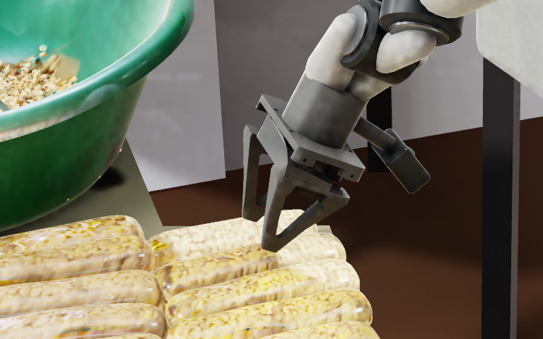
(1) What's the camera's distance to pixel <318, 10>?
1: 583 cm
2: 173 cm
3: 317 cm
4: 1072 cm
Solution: 3: 317 cm
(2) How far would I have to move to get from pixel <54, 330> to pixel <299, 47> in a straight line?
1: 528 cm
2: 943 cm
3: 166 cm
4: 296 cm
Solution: 3: 166 cm
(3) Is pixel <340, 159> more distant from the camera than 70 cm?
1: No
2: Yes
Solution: 2: Yes
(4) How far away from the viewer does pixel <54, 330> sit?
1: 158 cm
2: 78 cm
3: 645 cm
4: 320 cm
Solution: 1: 158 cm
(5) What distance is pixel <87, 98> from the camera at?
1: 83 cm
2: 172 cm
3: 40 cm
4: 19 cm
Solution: 2: 172 cm
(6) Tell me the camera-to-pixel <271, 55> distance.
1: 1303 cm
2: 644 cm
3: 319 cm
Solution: 3: 319 cm
